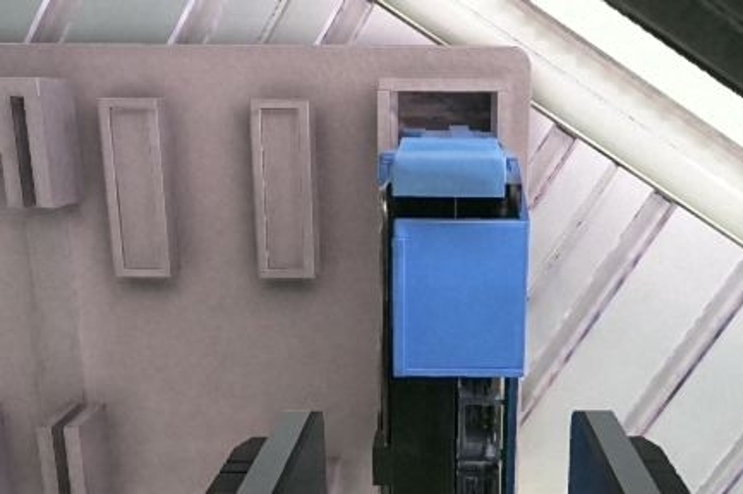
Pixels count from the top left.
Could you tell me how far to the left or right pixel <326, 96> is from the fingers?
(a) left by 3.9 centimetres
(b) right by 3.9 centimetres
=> (a)
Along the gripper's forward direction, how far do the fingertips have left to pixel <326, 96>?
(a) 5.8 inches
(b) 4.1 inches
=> (a)
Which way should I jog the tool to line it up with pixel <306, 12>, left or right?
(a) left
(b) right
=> (a)
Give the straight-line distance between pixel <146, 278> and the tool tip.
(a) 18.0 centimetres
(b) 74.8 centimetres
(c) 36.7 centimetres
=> (a)
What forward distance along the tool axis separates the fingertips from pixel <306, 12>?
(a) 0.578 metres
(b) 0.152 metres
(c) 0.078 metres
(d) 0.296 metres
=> (b)
